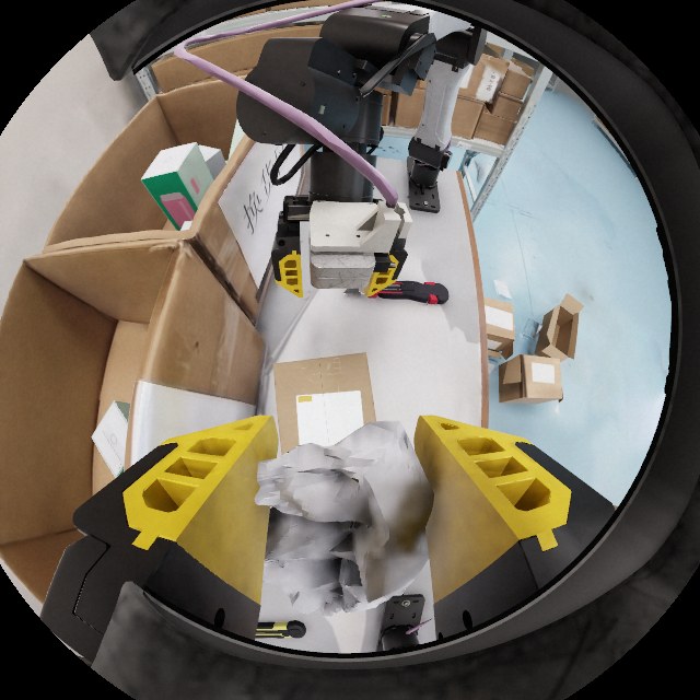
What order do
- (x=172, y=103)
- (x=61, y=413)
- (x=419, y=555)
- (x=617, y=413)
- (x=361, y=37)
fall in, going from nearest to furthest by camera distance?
(x=419, y=555)
(x=361, y=37)
(x=61, y=413)
(x=172, y=103)
(x=617, y=413)

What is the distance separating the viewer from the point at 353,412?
1.017 feet

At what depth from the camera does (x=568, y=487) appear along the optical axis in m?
0.042

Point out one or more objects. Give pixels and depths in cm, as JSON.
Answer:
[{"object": "white crumpled packing paper", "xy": [349, 531], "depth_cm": 9.3}]

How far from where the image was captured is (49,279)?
0.868 feet

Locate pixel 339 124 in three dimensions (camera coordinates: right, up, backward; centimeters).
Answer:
(-0.7, 14.1, -13.7)

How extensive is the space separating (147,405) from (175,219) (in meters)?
0.332

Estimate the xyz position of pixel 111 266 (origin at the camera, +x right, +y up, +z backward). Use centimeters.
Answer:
(-27.1, 9.5, -23.0)

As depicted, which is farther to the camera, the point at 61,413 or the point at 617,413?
the point at 617,413

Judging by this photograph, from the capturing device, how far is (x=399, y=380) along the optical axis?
46.3 centimetres

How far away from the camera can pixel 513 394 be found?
41.36 inches

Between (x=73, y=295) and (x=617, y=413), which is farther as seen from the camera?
(x=617, y=413)

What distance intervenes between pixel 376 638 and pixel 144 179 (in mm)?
836

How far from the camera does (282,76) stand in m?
0.098

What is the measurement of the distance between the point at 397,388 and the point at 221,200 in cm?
37.3

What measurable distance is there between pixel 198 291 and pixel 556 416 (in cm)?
156.4

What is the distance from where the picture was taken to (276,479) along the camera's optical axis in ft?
0.247

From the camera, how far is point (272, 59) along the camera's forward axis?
0.092 meters
